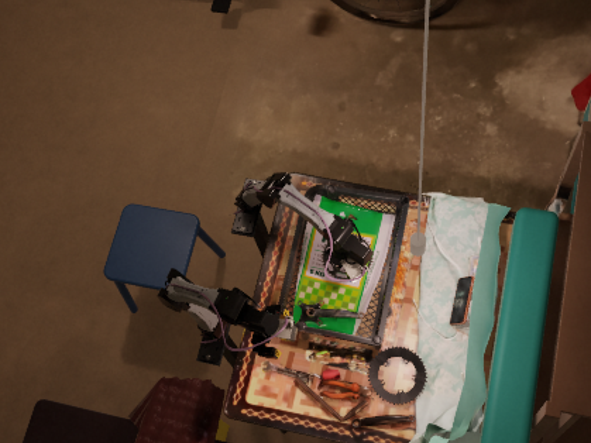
Q1. At what distance from the camera does the black plastic crate at (399, 220) appear?
A1. 2.84 meters

Q2. What's the camera's distance to the black chainring at (411, 354)?
A2. 2.76 meters

Q3. What is the distance between the camera and the pale green tablecloth at (447, 346)?
A3. 2.75 meters

Q4. How far away from the viewer does the surface at (471, 277) sit?
A4. 2.78 meters

Q5. If you stretched a string from the black plastic crate at (399, 220) straight to the surface at (247, 213), how long would it be?
A5. 0.53 meters

Q6. which one is more distant the surface at (251, 311) or the surface at (327, 381)
A6. The surface at (327, 381)

Q7. Tell me the distance from the viewpoint to the surface at (358, 421).
A7. 2.70 meters

